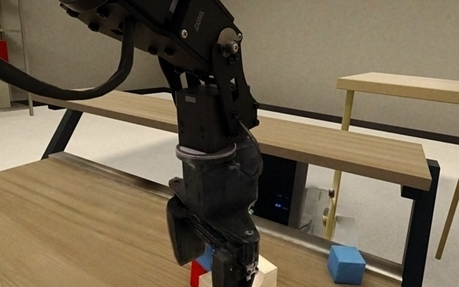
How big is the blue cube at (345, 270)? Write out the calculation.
True span ~ 4.1 cm
Edge pixels: (345, 284), (347, 246)
Span in the image = sqrt((347 - 345)**2 + (284 - 246)**2) = 38 px
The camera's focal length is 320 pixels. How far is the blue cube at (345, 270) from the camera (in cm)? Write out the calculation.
Distance from the camera = focal length * true span / span in the image = 320 * 4.1 / 38 = 34.5 cm
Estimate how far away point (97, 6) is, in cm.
12.2
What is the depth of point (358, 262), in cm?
34.5
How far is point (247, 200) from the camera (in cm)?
23.1
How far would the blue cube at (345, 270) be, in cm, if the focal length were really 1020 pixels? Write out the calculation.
Distance from the camera = focal length * true span / span in the image = 1020 * 4.1 / 38 = 110.1 cm
